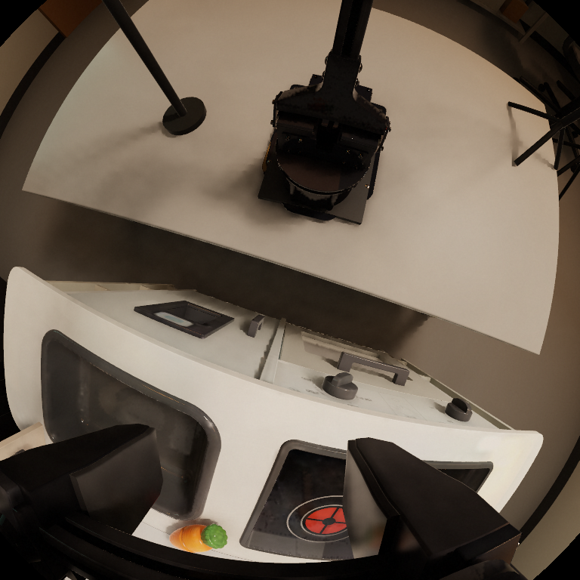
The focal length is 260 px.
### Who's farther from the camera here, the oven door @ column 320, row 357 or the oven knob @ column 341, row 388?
the oven door

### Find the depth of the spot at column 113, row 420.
about 266 millimeters

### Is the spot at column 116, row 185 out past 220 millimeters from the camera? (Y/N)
Y

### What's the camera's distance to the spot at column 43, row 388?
about 202 millimeters

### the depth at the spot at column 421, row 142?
about 317 millimeters

